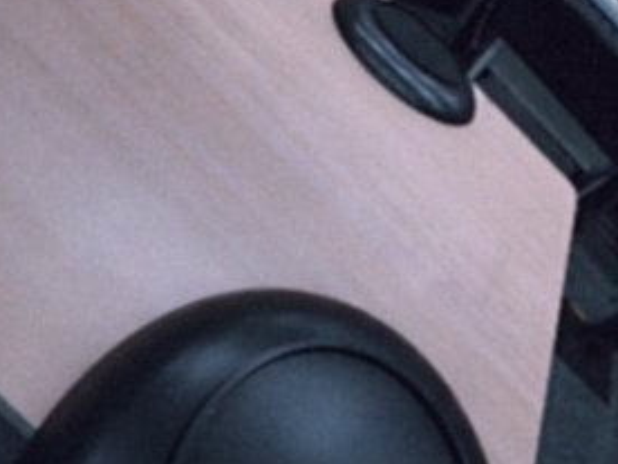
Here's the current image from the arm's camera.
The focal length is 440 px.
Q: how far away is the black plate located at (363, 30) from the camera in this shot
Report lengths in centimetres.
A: 44.0 centimetres
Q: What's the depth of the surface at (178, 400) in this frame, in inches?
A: 6.4 inches
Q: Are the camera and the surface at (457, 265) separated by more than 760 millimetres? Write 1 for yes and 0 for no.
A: 0
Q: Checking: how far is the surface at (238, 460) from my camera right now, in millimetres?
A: 156 millimetres
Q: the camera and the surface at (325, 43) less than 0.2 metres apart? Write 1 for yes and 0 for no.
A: 0
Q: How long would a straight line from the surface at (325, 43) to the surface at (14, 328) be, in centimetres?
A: 34.8 centimetres
